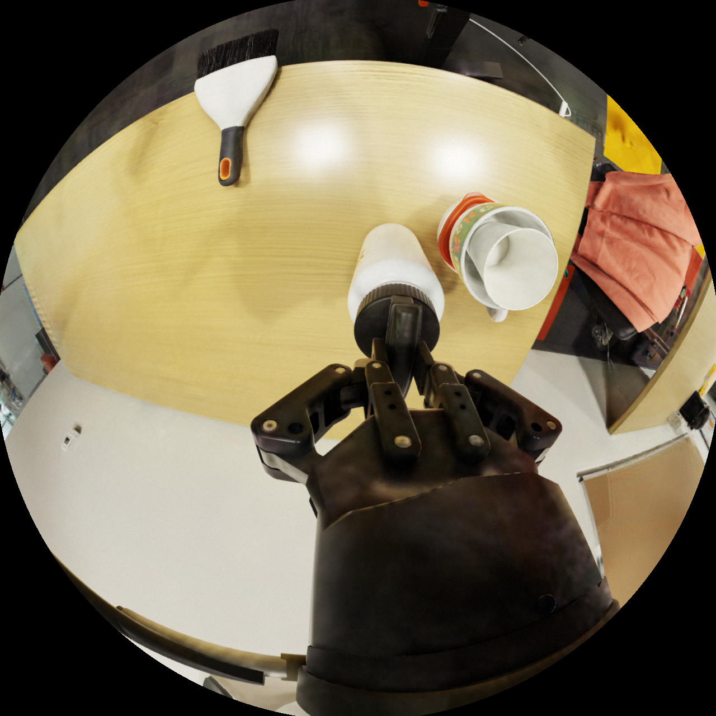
What distance separates the brush at [237, 112] from the camera (centimetres)? Use a full sentence.
The estimated depth of the brush at [237, 112] from the camera is 21.4 cm.
What distance separates the coral cloth at [607, 257] from the camera (centimetres)? Use a full sentence.
The estimated depth of the coral cloth at [607, 257] from the camera is 38.2 cm.
What distance separates the white cup at [528, 264] from the camera (centimetres)? Use a full sentence.
The estimated depth of the white cup at [528, 264] from the camera is 23.2 cm.
What distance separates the surface at [430, 567] from the camera (centimetres)? Use a full sentence.
The estimated depth of the surface at [430, 567] from the camera is 2.8 cm.
What distance separates the surface at [339, 266] from the camera (centimetres)? Use a full sentence.
The estimated depth of the surface at [339, 266] from the camera is 40.7 cm.
What distance separates the surface at [278, 347] from the camera (centimetres)? Use a full sentence.
The estimated depth of the surface at [278, 347] from the camera is 53.2 cm.
